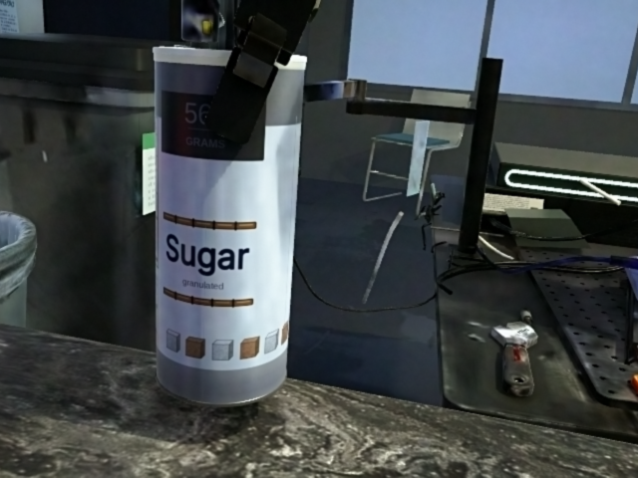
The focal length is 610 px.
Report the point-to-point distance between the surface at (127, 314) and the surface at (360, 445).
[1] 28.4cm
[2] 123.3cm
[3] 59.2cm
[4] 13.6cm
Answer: [2]
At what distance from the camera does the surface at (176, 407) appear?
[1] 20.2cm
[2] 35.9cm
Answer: [2]
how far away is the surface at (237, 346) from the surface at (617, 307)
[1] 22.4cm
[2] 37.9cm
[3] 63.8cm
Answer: [3]
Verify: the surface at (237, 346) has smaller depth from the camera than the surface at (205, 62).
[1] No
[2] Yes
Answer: [1]
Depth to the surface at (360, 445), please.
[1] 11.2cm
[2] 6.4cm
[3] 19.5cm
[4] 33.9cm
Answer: [4]
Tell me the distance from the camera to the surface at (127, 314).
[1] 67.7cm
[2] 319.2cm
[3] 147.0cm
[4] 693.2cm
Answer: [3]
